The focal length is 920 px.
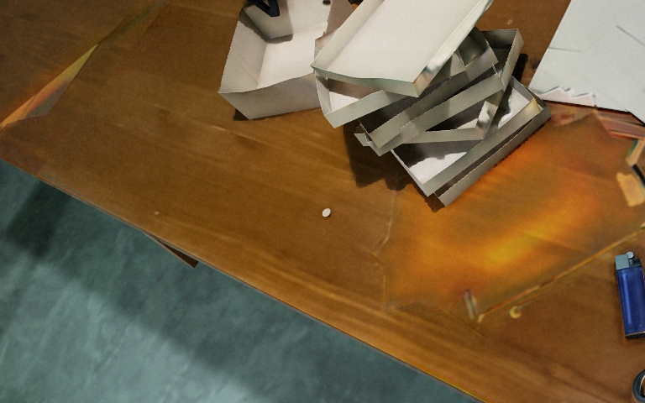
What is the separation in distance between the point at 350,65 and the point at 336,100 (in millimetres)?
41

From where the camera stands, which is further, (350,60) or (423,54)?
(350,60)

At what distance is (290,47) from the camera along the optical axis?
4.272 ft

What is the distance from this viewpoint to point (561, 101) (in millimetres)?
1004

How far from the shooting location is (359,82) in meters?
0.960

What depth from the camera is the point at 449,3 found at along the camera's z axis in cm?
97.5

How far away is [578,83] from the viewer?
1.004 m

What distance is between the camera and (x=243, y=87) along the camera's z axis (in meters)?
1.269

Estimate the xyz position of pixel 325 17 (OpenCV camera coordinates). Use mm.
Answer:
(4, -255, 1273)

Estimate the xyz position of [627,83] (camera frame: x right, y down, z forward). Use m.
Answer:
(0.322, -0.124, 0.971)

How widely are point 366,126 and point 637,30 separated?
312 mm

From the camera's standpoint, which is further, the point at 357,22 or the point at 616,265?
the point at 357,22

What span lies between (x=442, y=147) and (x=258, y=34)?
15.99 inches

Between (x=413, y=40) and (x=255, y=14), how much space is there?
393 millimetres

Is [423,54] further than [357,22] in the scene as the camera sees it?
No

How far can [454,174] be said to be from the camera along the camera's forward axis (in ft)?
3.234

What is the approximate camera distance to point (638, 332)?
82.2 cm

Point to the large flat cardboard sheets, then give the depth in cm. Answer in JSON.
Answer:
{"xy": [588, 28], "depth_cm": 103.7}
